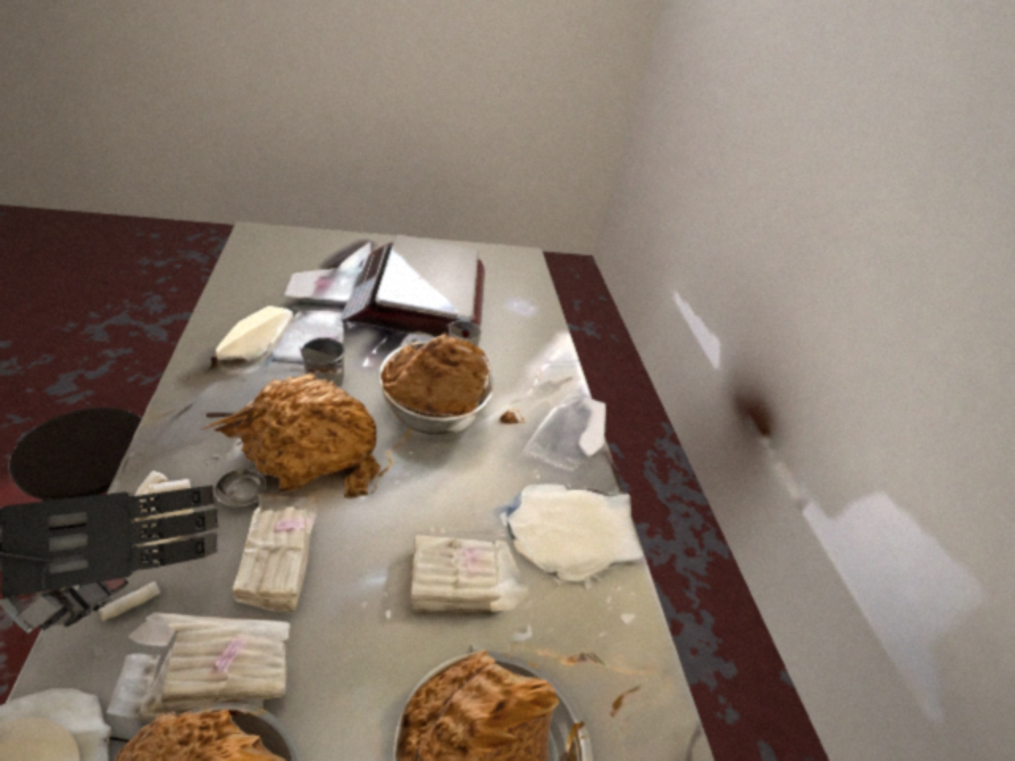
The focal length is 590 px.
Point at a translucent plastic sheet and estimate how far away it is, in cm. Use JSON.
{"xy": [563, 433], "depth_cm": 131.2}
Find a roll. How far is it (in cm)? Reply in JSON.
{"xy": [114, 609], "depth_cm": 86.4}
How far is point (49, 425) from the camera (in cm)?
150.6
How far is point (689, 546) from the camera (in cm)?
218.8
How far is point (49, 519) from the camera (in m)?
0.730
